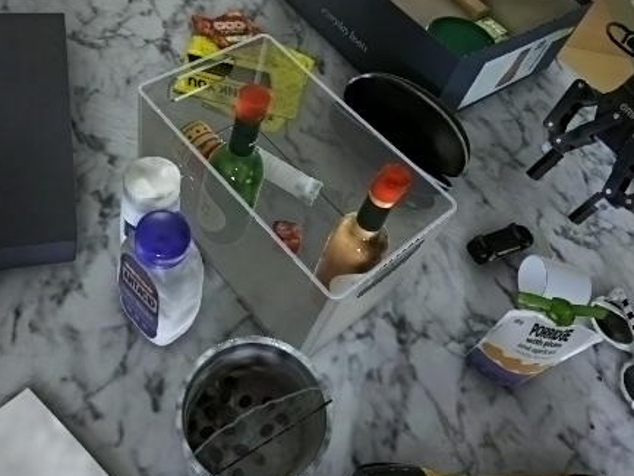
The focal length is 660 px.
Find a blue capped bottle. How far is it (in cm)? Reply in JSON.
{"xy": [161, 305], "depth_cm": 48.5}
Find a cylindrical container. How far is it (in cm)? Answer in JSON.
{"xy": [274, 368], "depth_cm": 45.5}
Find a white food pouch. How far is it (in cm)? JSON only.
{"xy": [526, 349], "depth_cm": 53.8}
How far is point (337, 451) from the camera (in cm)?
52.3
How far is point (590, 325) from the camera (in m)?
0.650
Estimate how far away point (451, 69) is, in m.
0.709
